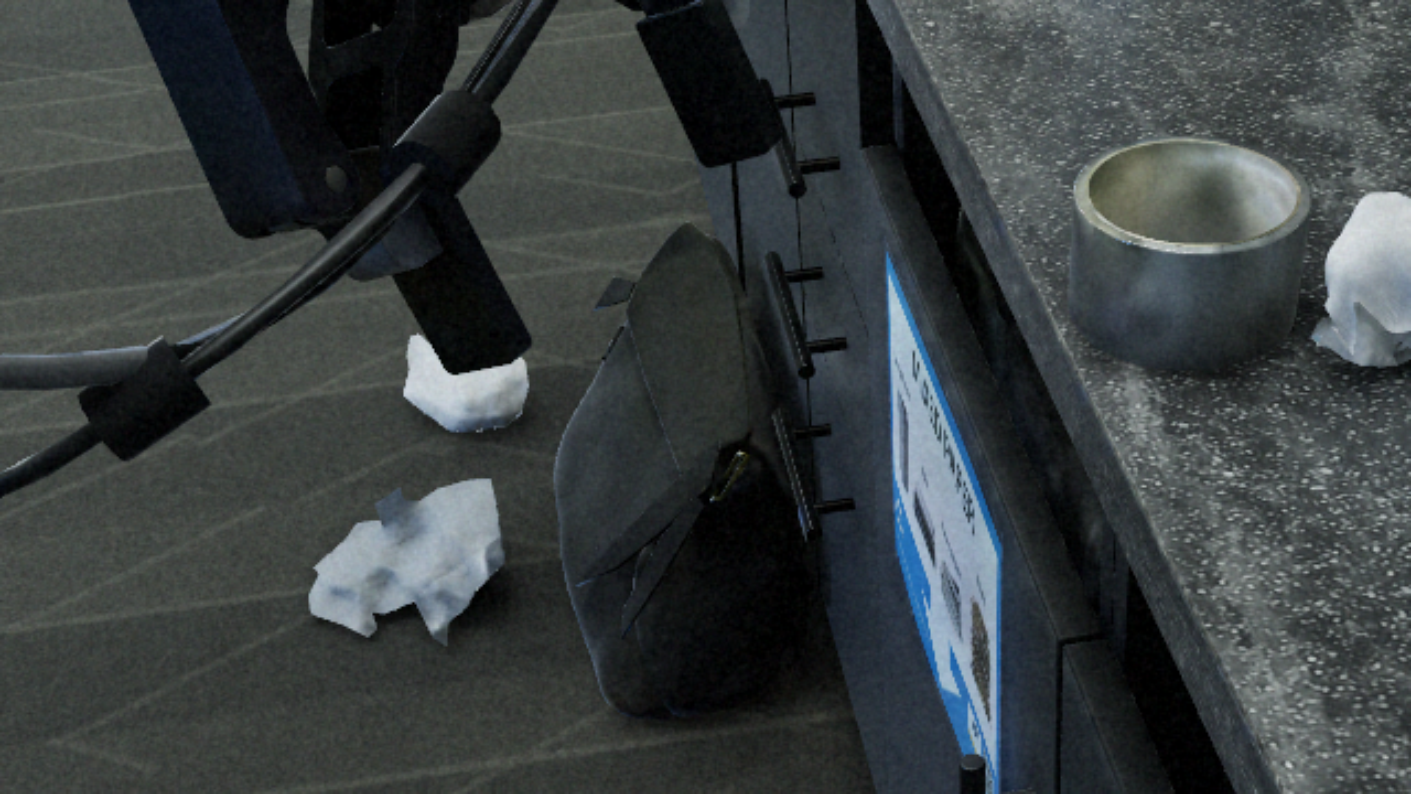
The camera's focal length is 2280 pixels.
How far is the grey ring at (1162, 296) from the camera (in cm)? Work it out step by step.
Actual size ≈ 8.2 cm
Opposite edges: (1069, 247), (1302, 259)
Apparent size = sqrt((1302 - 1069)^2 + (259 - 247)^2) = 233 px
Depth = focal length * actual size / apparent size = 2280 * 8.2 / 233 = 80.2 cm
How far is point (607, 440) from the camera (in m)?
2.09
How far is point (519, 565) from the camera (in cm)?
214.9
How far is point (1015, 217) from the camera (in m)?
0.92
